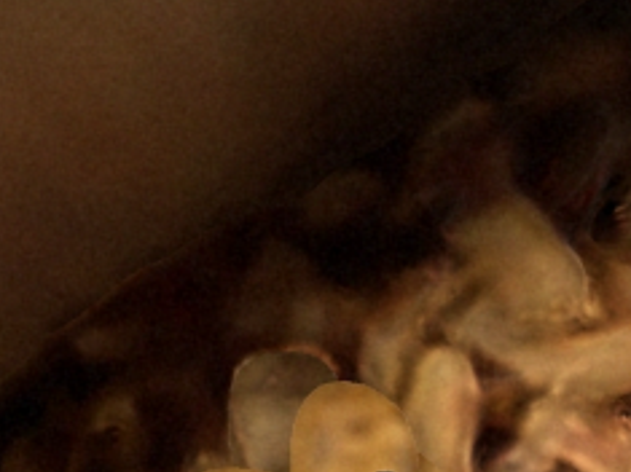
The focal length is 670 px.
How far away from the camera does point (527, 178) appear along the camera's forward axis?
150mm

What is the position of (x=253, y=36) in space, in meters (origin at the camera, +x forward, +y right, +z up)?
(0.099, -0.009, 0.027)

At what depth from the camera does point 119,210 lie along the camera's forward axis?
0.119m

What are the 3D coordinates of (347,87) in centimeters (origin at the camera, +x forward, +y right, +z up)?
(12.4, 0.5, 2.5)

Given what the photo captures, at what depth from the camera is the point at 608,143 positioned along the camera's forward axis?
0.454ft

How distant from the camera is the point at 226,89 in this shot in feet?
0.349

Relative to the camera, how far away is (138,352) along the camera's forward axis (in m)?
0.151

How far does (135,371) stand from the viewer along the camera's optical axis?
0.150m

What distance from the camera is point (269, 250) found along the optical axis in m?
0.151

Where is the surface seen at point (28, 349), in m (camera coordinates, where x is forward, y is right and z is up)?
(0.149, -0.066, -0.027)

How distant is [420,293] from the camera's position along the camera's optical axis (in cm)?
13.4

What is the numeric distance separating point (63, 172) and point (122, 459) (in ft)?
0.263

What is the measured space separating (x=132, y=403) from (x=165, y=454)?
0.054 ft

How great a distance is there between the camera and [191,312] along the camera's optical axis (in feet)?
0.512

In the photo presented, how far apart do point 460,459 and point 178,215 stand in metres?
0.073

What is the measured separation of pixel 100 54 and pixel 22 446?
4.33 inches
